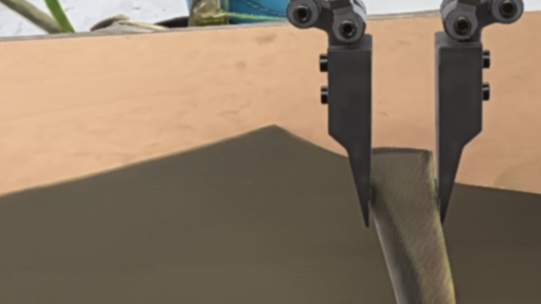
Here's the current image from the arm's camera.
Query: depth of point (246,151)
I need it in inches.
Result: It's about 19.1 in away.
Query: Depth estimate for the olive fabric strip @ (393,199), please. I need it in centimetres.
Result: It's about 29.5 cm away.
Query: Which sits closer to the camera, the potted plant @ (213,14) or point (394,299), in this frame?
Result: The closer one is point (394,299).
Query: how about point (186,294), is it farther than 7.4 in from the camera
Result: yes
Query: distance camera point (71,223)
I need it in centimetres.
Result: 45.1 cm from the camera.
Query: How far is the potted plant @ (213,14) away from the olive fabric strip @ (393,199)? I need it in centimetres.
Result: roughly 156.1 cm
